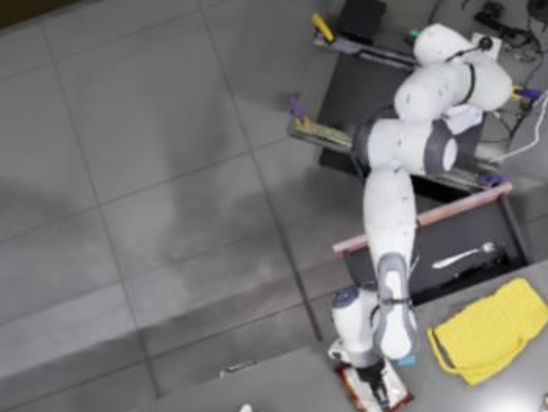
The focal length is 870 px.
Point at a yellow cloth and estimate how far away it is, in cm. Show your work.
Position in the image: (506, 310)
Endpoints: (440, 364), (543, 302)
Apparent size = √((543 - 440)² + (364 - 302)²) = 120 px
Physical size ≈ 30.4 cm
Depth = focal length × physical size / apparent size = 870 × 30.4 / 120 = 220.4 cm
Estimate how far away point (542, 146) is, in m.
3.229
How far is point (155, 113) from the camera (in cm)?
333.4
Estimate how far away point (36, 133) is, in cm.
334.5
